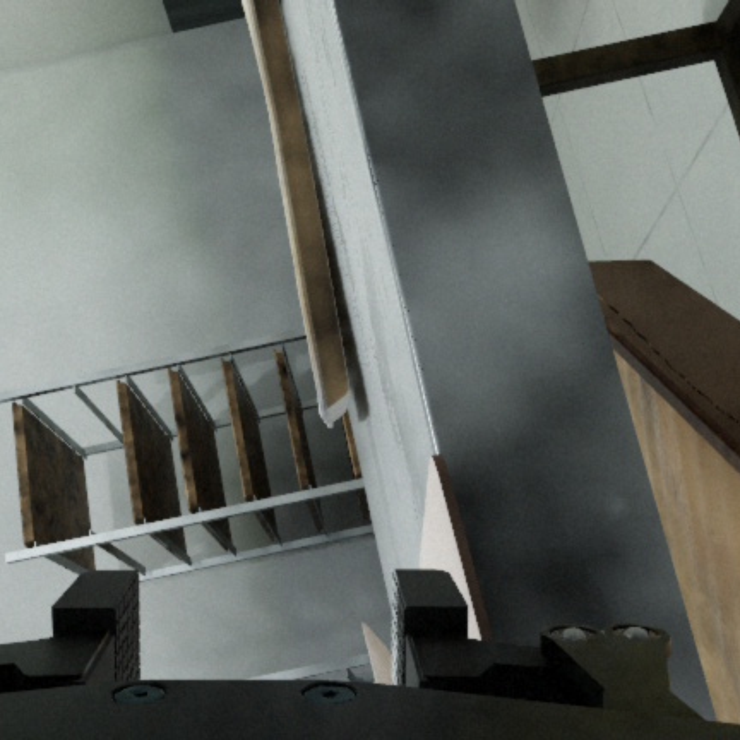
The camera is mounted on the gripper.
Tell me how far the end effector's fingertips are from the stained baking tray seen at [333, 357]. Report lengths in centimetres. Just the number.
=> 40.4
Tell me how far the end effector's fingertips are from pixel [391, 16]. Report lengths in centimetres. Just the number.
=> 15.6
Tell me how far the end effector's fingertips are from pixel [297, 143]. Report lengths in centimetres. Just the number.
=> 44.5
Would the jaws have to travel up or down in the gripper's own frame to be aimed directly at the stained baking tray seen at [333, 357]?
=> up
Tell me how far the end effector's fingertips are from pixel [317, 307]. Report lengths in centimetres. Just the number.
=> 40.9
